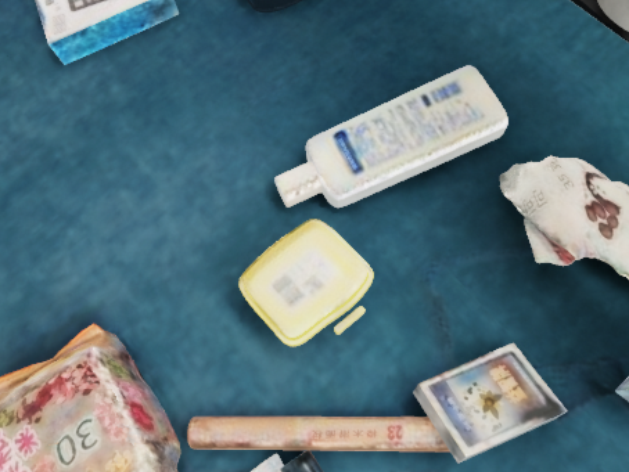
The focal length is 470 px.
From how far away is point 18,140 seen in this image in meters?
0.508

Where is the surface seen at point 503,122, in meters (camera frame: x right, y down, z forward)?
(0.160, -0.092, 0.445)

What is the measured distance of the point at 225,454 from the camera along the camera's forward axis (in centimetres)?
37.3

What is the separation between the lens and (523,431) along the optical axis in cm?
33.5

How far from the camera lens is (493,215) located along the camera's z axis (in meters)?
0.444

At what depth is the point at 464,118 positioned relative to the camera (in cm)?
44.4

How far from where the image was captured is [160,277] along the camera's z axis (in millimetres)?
438

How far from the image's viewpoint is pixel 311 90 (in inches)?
19.96

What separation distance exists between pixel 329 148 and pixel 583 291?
0.815 ft

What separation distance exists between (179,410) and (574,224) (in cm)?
36.0

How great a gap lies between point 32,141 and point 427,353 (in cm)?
46.9

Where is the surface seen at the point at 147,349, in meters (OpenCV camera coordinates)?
(-0.158, 0.109, 0.411)

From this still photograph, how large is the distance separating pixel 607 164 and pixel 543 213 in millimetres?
112

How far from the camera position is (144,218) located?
46.3 centimetres

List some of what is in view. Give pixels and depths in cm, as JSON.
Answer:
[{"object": "white lotion bottle", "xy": [399, 152], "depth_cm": 43.5}]
